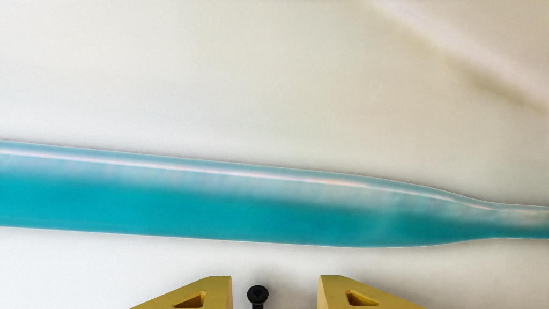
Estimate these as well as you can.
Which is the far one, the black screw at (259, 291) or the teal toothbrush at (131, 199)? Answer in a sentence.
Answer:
That's the black screw.
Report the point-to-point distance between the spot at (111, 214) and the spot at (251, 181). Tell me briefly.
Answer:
1.0 in
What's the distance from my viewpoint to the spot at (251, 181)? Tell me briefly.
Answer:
3.4 in.
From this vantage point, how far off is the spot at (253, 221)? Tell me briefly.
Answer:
3.4 in from the camera.
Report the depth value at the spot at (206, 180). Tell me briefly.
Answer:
3.4 in or so.
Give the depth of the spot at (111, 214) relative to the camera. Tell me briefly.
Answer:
Somewhere near 3.3 in.
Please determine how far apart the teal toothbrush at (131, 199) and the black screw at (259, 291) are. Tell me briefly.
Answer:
roughly 1.4 in
